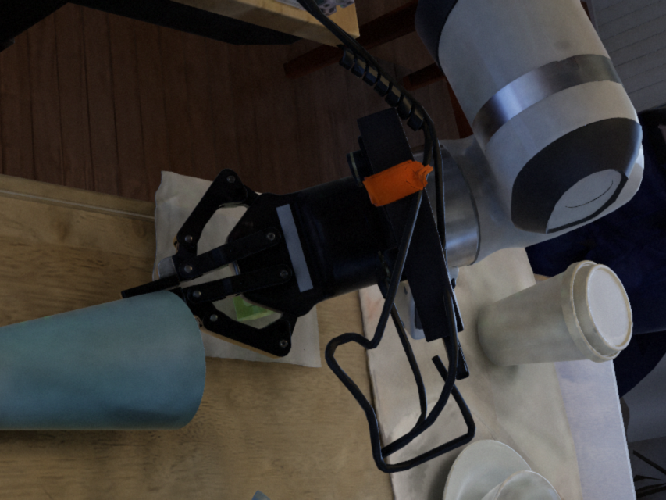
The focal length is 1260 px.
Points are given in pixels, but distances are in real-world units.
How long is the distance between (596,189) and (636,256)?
1297 millimetres

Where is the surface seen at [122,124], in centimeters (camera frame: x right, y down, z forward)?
(-35.8, -21.3, 213.1)

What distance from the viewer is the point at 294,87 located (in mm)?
2503

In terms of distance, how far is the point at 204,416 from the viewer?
87.5 cm

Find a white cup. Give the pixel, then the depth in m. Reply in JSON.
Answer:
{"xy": [535, 318], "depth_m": 1.097}

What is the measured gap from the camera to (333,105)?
2.583 metres

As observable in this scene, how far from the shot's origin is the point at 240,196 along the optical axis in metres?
0.808

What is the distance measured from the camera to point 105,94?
2119mm

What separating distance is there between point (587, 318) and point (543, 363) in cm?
16.5

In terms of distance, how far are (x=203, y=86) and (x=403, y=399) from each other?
1366 millimetres

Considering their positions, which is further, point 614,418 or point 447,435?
point 614,418

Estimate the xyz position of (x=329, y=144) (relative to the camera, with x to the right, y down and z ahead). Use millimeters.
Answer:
(-8, -212, 2539)

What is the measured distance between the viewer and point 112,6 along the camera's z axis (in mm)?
1094

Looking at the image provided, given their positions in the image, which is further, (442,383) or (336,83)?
(336,83)

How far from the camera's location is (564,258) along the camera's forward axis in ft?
6.789

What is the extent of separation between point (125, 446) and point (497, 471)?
402 mm

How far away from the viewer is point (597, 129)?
733 millimetres

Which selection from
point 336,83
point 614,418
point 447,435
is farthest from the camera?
point 336,83
